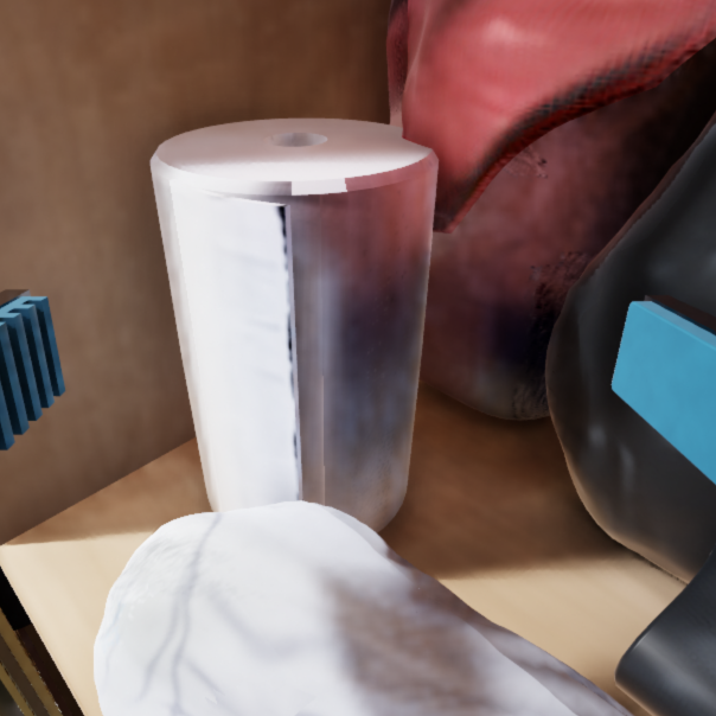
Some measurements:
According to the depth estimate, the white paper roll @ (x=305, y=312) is 13.9 centimeters from the camera.
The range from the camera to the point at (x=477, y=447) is 24.2 centimeters.
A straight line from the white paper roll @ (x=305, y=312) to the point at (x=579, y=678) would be 9.9 centimeters long.
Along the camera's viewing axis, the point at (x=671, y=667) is 12.5 centimeters out.
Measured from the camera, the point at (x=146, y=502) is 21.2 centimeters away.
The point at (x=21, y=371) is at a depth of 7.7 centimeters.
